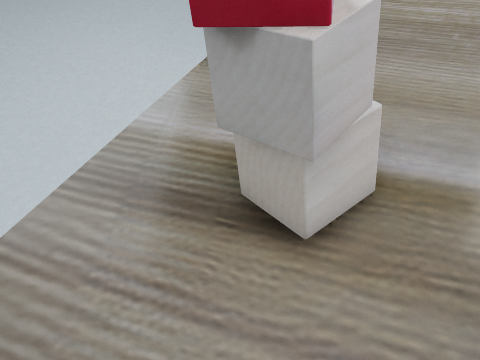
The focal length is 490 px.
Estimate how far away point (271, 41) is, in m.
0.10
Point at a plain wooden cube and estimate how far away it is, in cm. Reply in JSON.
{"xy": [333, 78], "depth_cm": 10.7}
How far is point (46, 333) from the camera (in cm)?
11.9
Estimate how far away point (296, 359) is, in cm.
10.9
